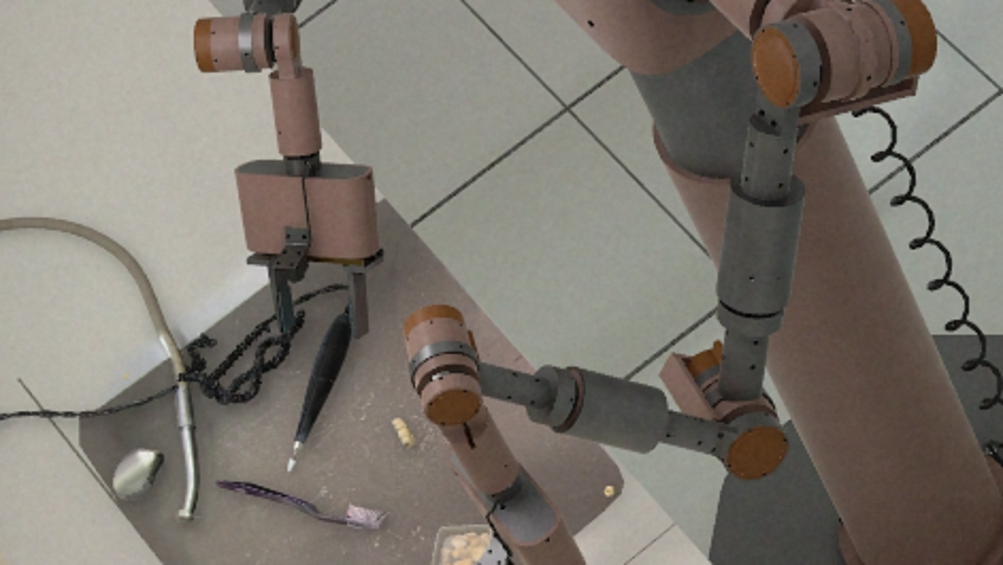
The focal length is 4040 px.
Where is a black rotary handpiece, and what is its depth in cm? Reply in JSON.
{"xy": [339, 337], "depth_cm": 404.4}
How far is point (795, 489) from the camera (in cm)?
471.8
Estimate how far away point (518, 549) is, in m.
3.469
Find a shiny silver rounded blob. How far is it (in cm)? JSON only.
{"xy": [135, 472], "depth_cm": 403.0}
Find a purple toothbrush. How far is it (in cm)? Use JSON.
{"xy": [360, 519], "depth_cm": 392.8}
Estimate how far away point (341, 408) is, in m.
4.024
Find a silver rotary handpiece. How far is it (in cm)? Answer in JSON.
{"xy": [190, 470], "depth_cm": 402.2}
